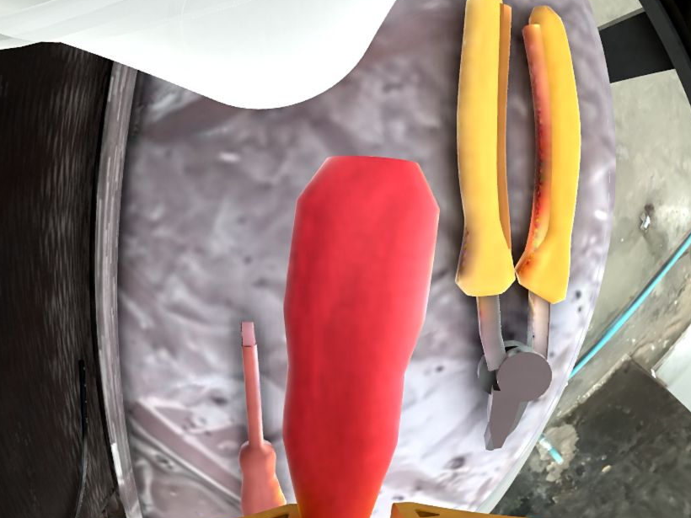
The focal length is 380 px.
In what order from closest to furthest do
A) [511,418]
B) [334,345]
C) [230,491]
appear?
[334,345] < [511,418] < [230,491]

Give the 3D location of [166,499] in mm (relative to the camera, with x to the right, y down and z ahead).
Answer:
(-113, 155, 188)

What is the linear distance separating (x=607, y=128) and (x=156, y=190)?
21.5cm

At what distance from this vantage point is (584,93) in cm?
14.4

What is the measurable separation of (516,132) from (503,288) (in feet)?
0.223

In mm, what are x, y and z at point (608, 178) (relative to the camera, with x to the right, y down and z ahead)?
(132, -41, 154)

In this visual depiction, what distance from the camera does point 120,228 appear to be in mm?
149

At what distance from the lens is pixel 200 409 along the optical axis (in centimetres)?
17.2

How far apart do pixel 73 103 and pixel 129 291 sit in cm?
9.0

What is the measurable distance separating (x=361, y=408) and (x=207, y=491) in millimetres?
196

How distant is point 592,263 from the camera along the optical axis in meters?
0.164

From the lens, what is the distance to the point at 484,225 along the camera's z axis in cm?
13.9

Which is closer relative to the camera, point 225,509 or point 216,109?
point 216,109

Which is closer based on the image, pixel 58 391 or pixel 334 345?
pixel 334 345

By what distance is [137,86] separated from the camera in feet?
0.444

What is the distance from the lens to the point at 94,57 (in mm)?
110

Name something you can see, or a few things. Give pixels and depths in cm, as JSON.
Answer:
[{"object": "yellow handled pliers", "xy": [489, 241], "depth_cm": 14.0}, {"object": "red screwdriver", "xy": [327, 309], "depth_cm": 5.0}]

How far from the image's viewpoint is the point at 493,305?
14.8 centimetres
